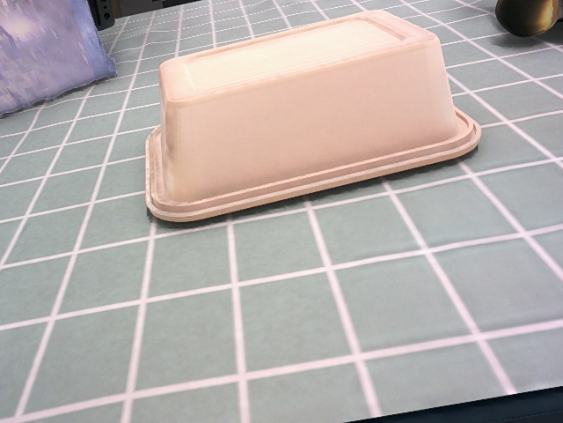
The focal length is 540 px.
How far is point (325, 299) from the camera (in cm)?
20.5
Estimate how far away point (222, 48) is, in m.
0.321
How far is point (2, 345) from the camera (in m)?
0.218
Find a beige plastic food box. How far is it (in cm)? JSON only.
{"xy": [221, 144], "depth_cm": 26.3}
